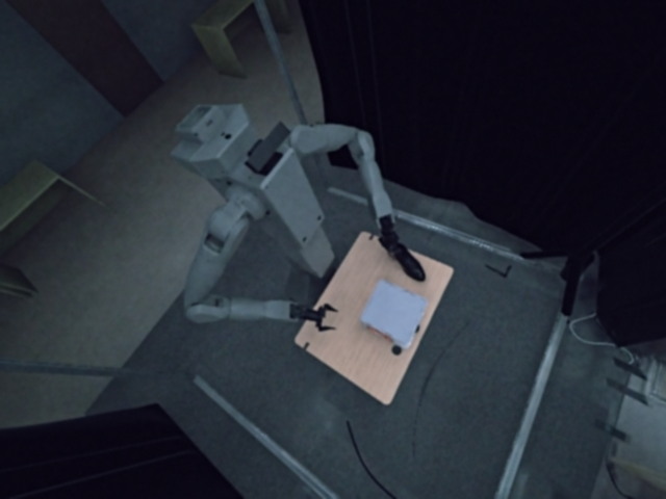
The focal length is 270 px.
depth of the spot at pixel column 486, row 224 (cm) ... 236
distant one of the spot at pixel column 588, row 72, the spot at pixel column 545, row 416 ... spot at pixel column 545, row 416
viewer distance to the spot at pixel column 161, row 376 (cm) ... 197
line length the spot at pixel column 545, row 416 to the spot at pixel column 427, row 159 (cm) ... 190
